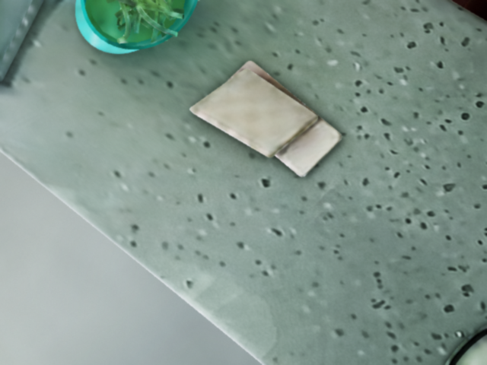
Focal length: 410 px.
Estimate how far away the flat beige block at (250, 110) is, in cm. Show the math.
True size ≈ 11.9 cm
Edge pixels: (216, 88), (293, 139)
Size in the image = √((293 − 216)² + (139 − 88)²) = 92 px
Depth = focal length × true size / size in the image = 410 × 11.9 / 92 = 53.0 cm
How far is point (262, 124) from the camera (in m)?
0.518
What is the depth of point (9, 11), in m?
0.595
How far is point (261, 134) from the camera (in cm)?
51.7
